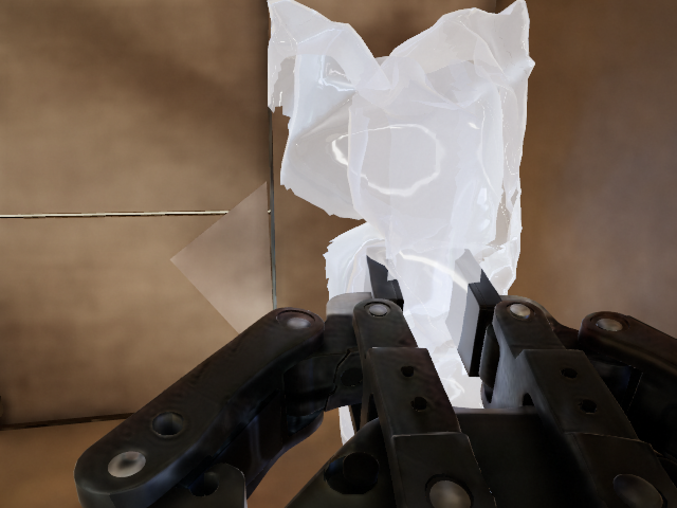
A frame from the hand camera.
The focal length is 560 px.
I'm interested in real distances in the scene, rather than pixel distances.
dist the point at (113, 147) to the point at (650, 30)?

0.198 metres.

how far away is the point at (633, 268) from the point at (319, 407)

0.109 metres.

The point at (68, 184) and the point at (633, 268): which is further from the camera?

The point at (68, 184).

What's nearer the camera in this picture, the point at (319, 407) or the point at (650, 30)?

The point at (319, 407).

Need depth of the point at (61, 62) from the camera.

0.220 metres.

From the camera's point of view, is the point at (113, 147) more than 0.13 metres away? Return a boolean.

True

